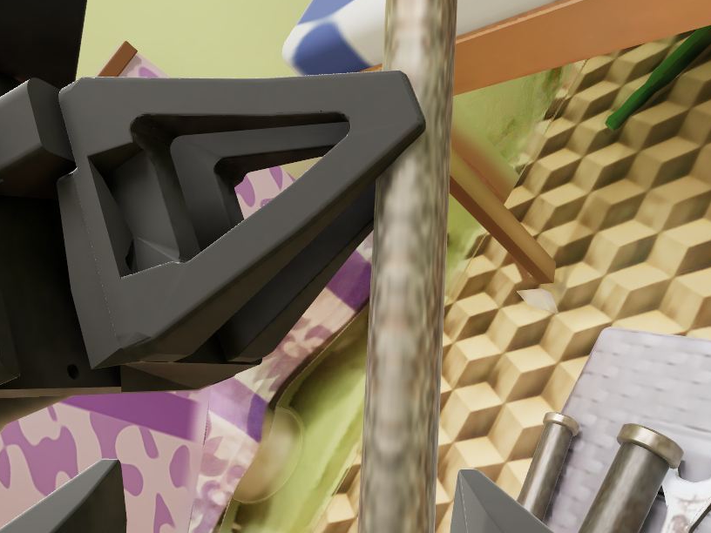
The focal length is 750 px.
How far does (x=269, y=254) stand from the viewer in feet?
0.522

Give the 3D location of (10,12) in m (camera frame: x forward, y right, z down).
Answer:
(0.204, -0.096, -0.071)

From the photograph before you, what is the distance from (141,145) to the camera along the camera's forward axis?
168 mm

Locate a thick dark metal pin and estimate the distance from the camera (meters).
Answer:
[628,483], 0.468 meters

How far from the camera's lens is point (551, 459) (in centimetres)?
53.3

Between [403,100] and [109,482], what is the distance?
0.329 feet

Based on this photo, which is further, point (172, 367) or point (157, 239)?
point (172, 367)

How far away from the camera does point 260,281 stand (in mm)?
166

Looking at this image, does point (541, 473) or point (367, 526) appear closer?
point (367, 526)

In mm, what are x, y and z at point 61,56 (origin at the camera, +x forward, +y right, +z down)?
(224, -90, -64)

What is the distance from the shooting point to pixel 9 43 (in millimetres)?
204

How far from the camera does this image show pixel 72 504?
89 millimetres

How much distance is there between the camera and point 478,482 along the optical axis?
10.5 centimetres

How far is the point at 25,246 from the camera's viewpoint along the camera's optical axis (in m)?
0.173

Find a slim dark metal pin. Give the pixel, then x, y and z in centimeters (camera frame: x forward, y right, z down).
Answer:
[545, 467], at (53.1, 13.2, 14.1)

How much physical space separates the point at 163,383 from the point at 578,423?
16.27 inches

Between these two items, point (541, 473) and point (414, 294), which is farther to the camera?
point (541, 473)

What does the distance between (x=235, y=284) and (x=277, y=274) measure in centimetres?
3.3

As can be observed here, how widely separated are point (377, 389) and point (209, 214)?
0.072m
